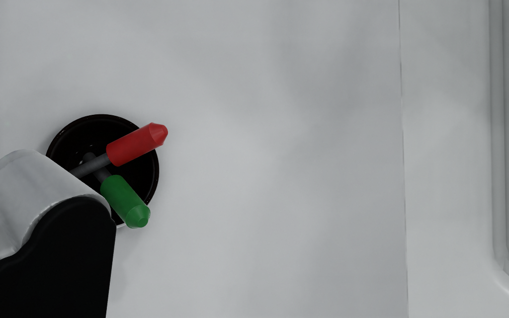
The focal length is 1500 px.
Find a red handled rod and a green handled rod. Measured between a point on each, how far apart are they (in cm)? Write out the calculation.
Red handled rod: at (146, 139), depth ≈ 64.9 cm
Green handled rod: at (111, 184), depth ≈ 65.3 cm
Gap across the image ≈ 2.5 cm
Depth gap = 65.3 − 64.9 = 0.4 cm
Total distance = √(gap across the image² + depth gap²) = √(2.5² + 0.4²) = 2.5 cm
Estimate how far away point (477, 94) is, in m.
1.18
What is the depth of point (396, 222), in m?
0.69
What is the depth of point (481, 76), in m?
1.18
